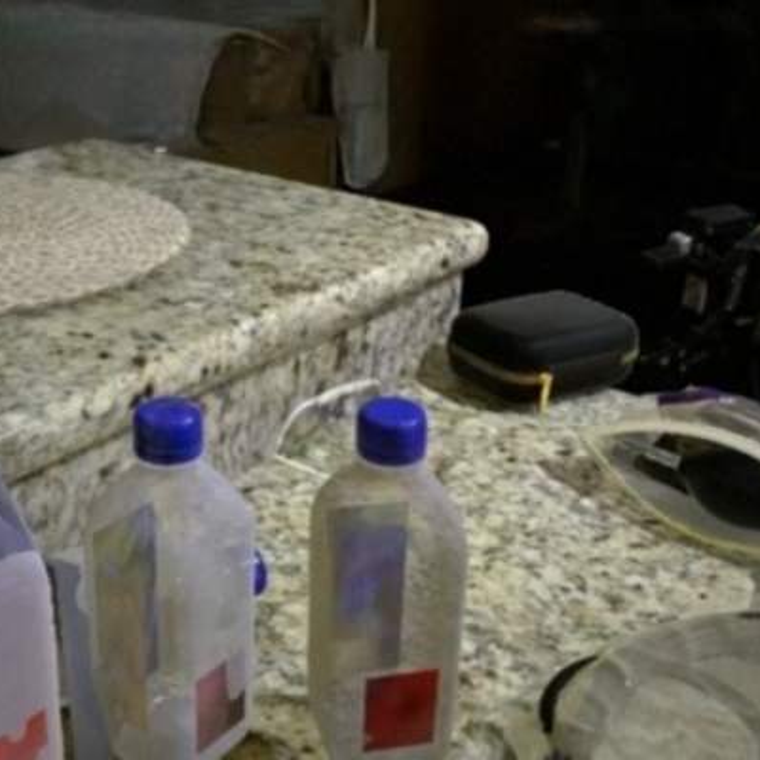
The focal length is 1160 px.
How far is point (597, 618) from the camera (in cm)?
66.2
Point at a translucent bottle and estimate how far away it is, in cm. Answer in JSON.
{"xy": [358, 608], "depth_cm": 50.0}
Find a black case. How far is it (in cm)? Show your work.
Location: (493, 346)
Edges: (452, 370), (638, 333)
Size in pixels = sqrt((638 - 452)^2 + (370 - 333)^2) = 190 px
True size ≈ 15.0 cm
Depth = focal length * true size / size in pixels = 1160 * 15.0 / 190 = 91.6 cm
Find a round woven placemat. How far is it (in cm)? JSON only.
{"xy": [65, 230], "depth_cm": 92.5}
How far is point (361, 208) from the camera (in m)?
1.011
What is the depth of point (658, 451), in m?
0.777
